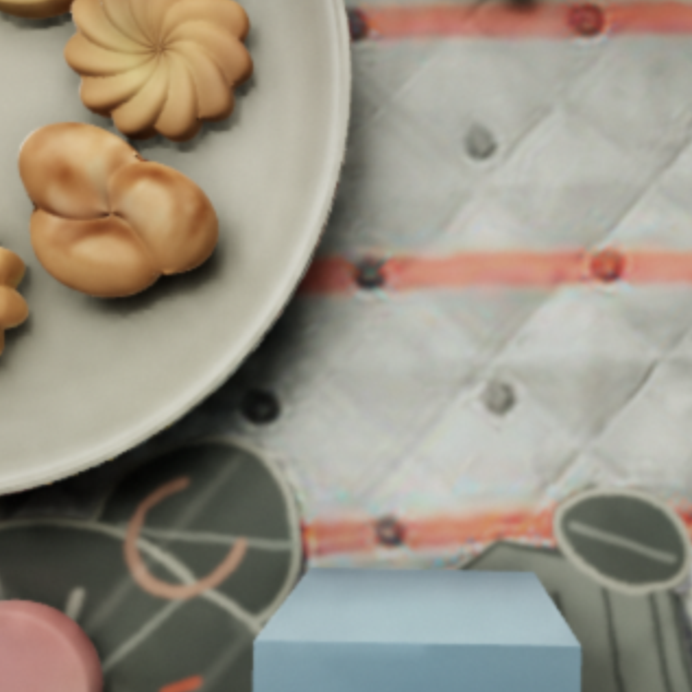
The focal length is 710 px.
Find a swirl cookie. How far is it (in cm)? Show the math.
Pixel: (145, 75)
Endpoints: (65, 46), (243, 46)
Size in pixels = 243 − 65 = 178 px
True size ≈ 4.5 cm
Distance from the camera = focal length × true size ÷ size in pixels = 710 × 4.5 ÷ 178 = 17.9 cm
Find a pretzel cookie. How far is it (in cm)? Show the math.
Pixel: (110, 219)
Endpoints: (17, 168), (191, 268)
Size in pixels = √((191 − 17)² + (268 − 168)²) = 201 px
True size ≈ 4.6 cm
Distance from the camera = focal length × true size ÷ size in pixels = 710 × 4.6 ÷ 201 = 16.2 cm
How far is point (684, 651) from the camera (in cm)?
18.9
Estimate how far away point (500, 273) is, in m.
0.19
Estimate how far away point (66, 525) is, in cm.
18.6
